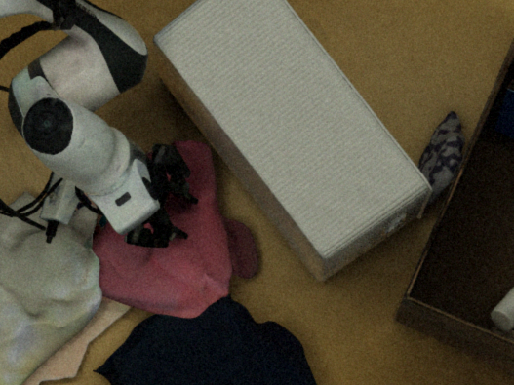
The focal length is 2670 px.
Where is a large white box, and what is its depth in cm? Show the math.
Position in the image: (320, 207)
Opposite edges: (194, 2), (380, 241)
Size in pixels = sqrt((380 - 194)**2 + (241 - 2)**2) = 303 px
Physical size ~ 39.2 cm
Distance from the camera = focal length * physical size / size in pixels = 2670 * 39.2 / 303 = 345.4 cm
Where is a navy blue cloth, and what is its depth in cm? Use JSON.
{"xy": [157, 383], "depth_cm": 351.7}
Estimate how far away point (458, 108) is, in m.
3.624
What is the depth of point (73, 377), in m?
3.606
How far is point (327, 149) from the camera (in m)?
3.344
